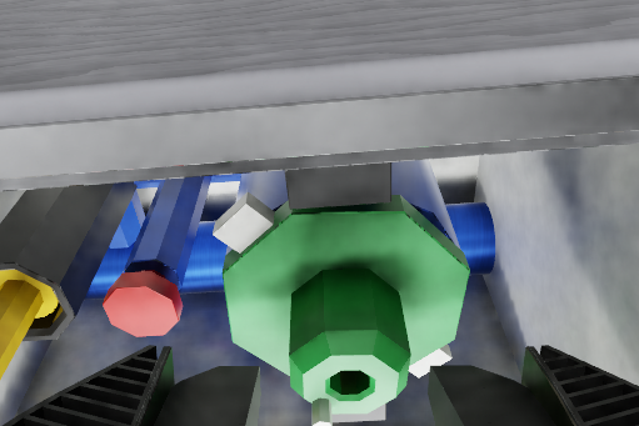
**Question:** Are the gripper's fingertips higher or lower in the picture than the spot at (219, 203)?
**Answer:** lower

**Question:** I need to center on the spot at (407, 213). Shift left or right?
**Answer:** right

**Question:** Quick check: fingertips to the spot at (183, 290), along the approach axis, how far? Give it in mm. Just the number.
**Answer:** 103

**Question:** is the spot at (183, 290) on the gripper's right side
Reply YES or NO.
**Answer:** NO

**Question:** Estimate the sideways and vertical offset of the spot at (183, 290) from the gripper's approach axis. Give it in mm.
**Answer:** left 60 / down 23

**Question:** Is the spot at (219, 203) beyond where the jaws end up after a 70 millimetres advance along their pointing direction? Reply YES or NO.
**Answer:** YES

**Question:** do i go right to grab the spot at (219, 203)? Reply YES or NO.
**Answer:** NO

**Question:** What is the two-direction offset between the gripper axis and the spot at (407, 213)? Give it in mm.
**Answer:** right 14 / up 34

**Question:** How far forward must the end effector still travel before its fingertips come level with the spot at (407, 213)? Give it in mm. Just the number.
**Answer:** 11

